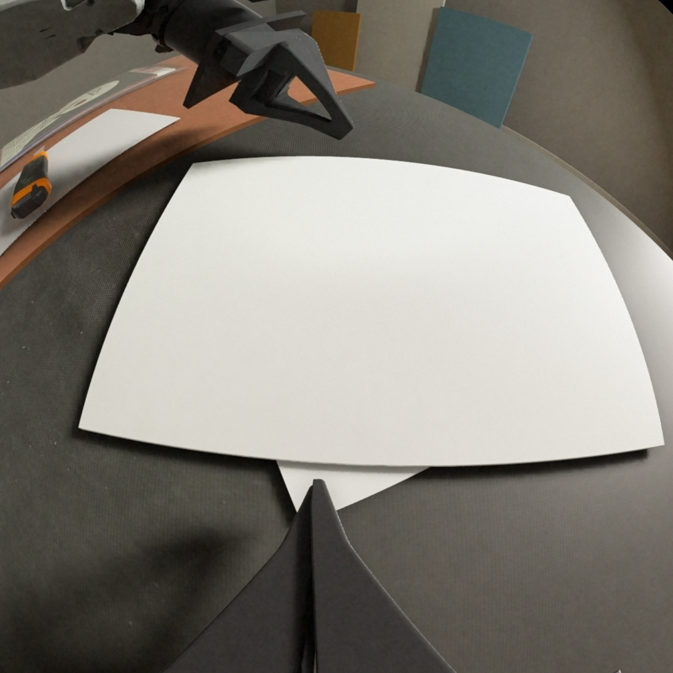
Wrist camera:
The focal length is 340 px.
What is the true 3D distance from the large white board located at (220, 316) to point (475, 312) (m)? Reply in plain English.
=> The real-world distance between the large white board located at (220, 316) and point (475, 312) is approximately 0.120 meters.
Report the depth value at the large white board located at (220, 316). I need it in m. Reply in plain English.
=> The photo places the large white board located at (220, 316) at a depth of 0.146 meters.
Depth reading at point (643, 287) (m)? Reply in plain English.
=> Along the camera's viewing axis, point (643, 287) is 0.180 meters out.
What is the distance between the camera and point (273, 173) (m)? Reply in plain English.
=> In this image, the depth of point (273, 173) is roughly 0.204 meters.
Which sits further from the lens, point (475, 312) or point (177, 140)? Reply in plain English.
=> Of point (177, 140) and point (475, 312), the one farther from the camera is point (177, 140).
